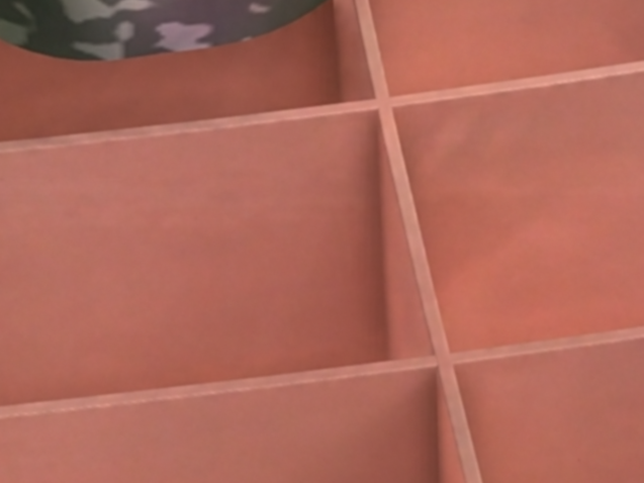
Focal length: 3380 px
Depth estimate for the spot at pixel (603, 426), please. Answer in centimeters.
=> roughly 54.9 cm
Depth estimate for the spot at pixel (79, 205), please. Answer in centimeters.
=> roughly 57.8 cm
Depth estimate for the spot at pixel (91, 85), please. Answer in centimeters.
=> roughly 64.0 cm
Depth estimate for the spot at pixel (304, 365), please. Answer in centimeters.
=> roughly 61.7 cm
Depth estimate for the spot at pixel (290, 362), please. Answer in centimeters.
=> roughly 61.6 cm
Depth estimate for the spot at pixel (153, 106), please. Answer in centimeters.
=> roughly 64.7 cm
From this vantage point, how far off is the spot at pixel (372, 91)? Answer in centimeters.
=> roughly 57.6 cm
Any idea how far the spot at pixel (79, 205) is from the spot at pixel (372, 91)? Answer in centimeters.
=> roughly 5.4 cm
